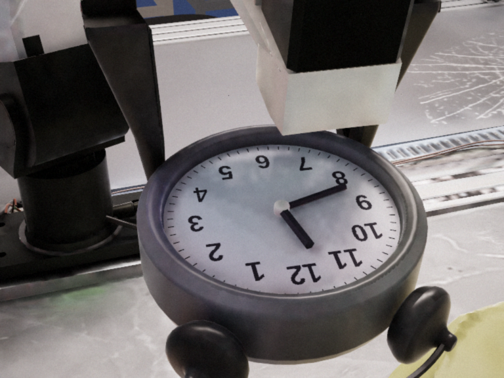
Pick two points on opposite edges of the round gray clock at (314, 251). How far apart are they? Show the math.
Physical size ~ 9.4 cm
Opposite edges: (139, 251), (424, 251)
Size in pixels = 424 - 139 = 285 px
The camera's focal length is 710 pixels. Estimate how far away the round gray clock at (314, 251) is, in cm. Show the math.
Depth = focal length * physical size / size in pixels = 710 * 9.4 / 285 = 23.4 cm
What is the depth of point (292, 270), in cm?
23.4
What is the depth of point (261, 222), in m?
0.252
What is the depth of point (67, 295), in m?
0.489
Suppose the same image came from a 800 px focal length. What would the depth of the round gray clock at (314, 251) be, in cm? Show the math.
Depth = focal length * physical size / size in pixels = 800 * 9.4 / 285 = 26.4 cm
